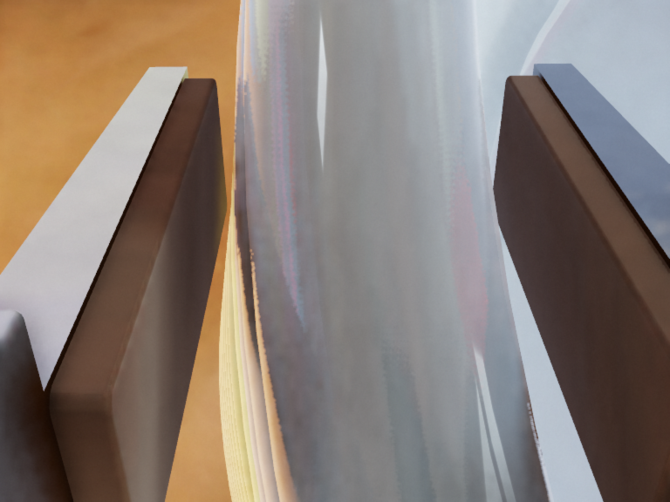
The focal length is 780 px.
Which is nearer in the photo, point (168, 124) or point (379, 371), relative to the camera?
point (379, 371)

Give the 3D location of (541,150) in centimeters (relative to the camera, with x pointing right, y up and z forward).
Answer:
(1.7, 0.8, 6.5)

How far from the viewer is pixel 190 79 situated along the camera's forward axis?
7.6 centimetres

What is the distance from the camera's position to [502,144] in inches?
3.12

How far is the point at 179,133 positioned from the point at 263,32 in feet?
0.057

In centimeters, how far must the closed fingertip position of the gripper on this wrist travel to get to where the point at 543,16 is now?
13.2

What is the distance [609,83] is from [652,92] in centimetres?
1.2

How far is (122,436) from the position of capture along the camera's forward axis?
4.1 cm

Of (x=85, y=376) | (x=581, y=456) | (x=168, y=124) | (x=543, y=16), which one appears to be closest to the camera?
(x=85, y=376)

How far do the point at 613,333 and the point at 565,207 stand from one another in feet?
0.042

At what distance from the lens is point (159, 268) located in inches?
1.97

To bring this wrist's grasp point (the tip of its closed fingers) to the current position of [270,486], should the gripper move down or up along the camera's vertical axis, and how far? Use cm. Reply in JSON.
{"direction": "down", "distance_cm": 2.9}

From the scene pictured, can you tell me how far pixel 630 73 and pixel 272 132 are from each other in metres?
0.174

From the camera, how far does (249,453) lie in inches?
3.15

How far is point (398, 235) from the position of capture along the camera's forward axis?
4.4cm

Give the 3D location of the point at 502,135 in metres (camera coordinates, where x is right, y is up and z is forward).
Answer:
(0.017, 0.012, 0.080)

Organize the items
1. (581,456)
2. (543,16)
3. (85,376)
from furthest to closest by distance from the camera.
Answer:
(543,16)
(581,456)
(85,376)

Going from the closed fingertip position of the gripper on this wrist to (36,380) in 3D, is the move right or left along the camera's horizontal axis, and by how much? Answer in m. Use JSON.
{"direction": "left", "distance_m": 0.017}

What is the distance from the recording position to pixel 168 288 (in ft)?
0.174

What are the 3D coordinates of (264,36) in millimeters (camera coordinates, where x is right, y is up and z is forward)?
(-5, 14, 50)

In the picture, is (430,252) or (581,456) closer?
(430,252)

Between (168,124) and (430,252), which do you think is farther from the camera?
(168,124)

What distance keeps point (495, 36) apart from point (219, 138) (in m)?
0.119

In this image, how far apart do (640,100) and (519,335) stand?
0.070m

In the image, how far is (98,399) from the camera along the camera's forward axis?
0.039 m

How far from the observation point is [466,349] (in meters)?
0.044

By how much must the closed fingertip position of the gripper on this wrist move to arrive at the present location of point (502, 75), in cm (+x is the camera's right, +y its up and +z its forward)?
(3.8, 3.1, 10.6)
